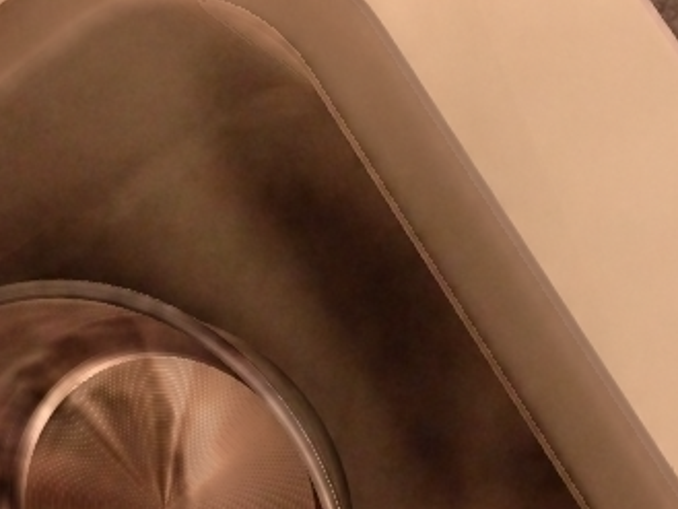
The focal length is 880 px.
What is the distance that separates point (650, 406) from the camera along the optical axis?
133 mm

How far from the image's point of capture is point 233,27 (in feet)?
0.521

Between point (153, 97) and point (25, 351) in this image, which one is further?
point (25, 351)

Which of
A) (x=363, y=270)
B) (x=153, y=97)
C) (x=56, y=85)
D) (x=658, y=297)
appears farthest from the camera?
(x=363, y=270)

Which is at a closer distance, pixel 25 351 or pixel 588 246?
pixel 588 246

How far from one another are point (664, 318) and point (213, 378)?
0.385ft

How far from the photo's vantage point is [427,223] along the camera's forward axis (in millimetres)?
136

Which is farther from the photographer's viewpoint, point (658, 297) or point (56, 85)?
point (56, 85)

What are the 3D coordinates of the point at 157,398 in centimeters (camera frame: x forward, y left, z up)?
(21.9, 4.5, -3.6)

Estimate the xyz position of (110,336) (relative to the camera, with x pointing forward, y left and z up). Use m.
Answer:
(0.220, 0.057, -0.021)

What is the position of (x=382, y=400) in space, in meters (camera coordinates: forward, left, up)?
(0.206, -0.010, -0.034)

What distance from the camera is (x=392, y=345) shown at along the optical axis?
205mm

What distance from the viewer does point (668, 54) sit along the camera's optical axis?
0.431ft

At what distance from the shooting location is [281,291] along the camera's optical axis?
212 mm

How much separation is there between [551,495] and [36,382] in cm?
13.0

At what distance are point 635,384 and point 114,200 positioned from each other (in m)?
0.137

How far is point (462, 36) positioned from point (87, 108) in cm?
7.9

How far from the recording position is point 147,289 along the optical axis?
0.723ft

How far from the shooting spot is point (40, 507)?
22.8 cm

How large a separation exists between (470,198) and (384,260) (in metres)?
0.072

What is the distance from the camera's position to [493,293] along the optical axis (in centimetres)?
13.3

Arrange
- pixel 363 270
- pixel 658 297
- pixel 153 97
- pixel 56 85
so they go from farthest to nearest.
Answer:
pixel 363 270 → pixel 153 97 → pixel 56 85 → pixel 658 297
